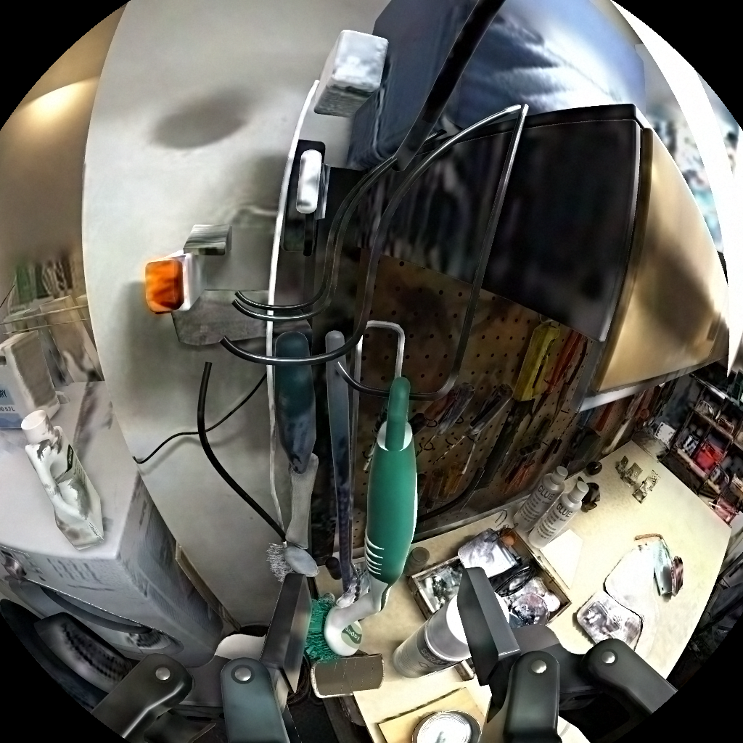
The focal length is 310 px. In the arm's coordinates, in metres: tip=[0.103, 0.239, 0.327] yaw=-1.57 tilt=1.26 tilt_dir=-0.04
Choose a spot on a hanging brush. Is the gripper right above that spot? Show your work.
Hanging brush: at (297, 437)
Where the gripper would land: (343, 679)
Gap right in the picture ≈ -0.044 m
Gap up in the picture ≈ 0.078 m
Picture right, in the arm's axes = (cos(yaw), sin(yaw)) = (cos(-1.57), sin(-1.57)) = (0.001, -1.000)
Picture up, in the arm's axes = (-sin(yaw), cos(yaw)) = (1.000, 0.001)
Move = gap right × picture right + gap up × picture up = -0.044 × (0.001, -1.000) + 0.078 × (1.000, 0.001) = (0.078, 0.044) m
Target = tip + move = (0.103, 0.239) + (0.078, 0.044) = (0.181, 0.283) m
Distance to move = √(0.078² + 0.044²) = 0.090 m
Lined up (within 0.02 m)? 0.090 ≥ 0.02, so no
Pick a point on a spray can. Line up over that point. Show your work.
Spray can: at (416, 665)
Where the gripper would land: (343, 679)
Gap right in the picture ≈ 0.085 m
Gap up in the picture ≈ 0.014 m
Picture right, in the arm's axes = (cos(yaw), sin(yaw)) = (cos(-1.57), sin(-1.57)) = (0.001, -1.000)
Picture up, in the arm's axes = (-sin(yaw), cos(yaw)) = (1.000, 0.001)
Move = gap right × picture right + gap up × picture up = 0.085 × (0.001, -1.000) + 0.014 × (1.000, 0.001) = (0.014, -0.085) m
Target = tip + move = (0.103, 0.239) + (0.014, -0.085) = (0.117, 0.154) m
Distance to move = √(0.014² + (-0.085)²) = 0.086 m
Lined up before the move (within 0.02 m)? 0.086 ≥ 0.02, so no
